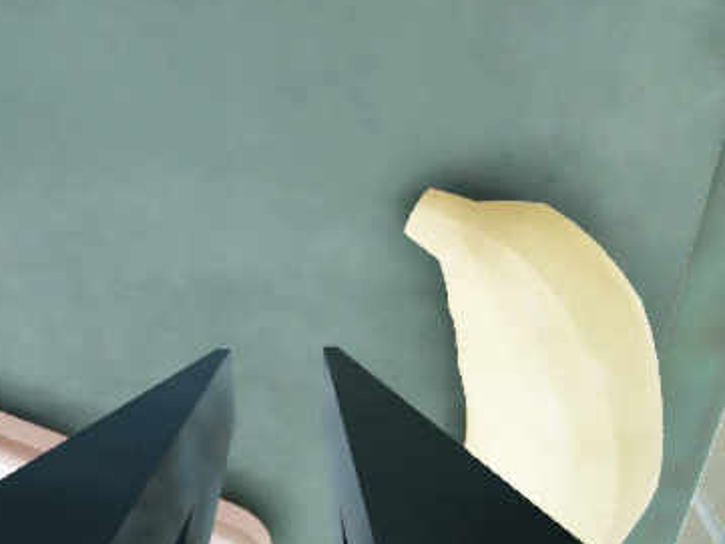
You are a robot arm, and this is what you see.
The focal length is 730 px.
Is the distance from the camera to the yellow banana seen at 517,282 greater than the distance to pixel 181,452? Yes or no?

Yes.

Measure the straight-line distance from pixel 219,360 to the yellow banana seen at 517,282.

About 67 mm.

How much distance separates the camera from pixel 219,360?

It's about 76 mm away.

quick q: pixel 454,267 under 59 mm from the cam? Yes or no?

No.

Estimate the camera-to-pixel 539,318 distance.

Maybe 128 mm.

